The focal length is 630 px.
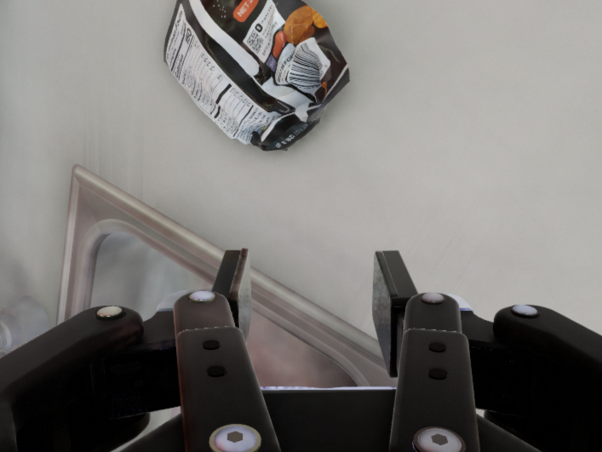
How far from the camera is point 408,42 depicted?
1.184 ft

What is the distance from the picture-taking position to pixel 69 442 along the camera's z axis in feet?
0.379

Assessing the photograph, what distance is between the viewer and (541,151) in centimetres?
33.6

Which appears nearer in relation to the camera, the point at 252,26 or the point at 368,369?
the point at 252,26

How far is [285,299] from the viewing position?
449 millimetres

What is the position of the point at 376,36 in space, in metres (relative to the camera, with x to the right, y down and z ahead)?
(0.044, -0.111, 0.370)

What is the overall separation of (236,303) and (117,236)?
457 millimetres

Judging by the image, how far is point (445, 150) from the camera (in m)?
0.364

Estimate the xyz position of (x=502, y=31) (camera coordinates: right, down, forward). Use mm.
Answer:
(106, -102, 332)

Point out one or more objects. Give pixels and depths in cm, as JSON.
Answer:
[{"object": "snack packet", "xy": [251, 42], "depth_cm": 38.0}]

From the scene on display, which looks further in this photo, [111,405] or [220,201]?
[220,201]

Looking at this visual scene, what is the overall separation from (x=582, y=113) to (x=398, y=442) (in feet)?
0.935

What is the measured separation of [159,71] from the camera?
0.468 metres

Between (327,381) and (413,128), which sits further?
(327,381)

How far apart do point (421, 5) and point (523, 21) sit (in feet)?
0.188

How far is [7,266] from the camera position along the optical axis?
643 mm

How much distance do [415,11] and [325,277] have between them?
180mm

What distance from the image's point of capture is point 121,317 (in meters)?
0.127
